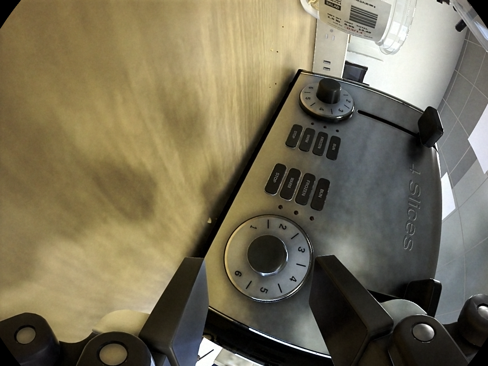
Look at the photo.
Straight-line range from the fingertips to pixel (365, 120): 15.4 cm.
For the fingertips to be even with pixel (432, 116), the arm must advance 4.8 cm.
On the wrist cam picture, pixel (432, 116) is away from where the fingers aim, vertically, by 8.5 cm up.
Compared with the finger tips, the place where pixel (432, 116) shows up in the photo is higher.
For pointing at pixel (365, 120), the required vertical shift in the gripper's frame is up.
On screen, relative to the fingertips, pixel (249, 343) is lower.
